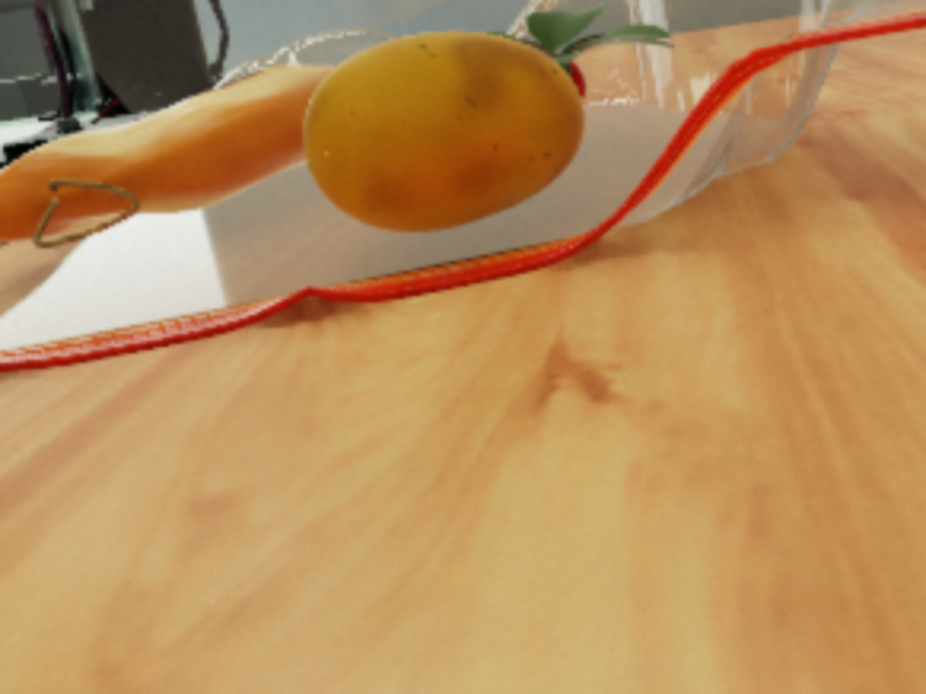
Jaw opening for the yellow fake food at pixel (x=517, y=109)?
~4.4 cm
how long is the yellow fake food at pixel (x=517, y=109) actually, not in the image
~6.7 cm
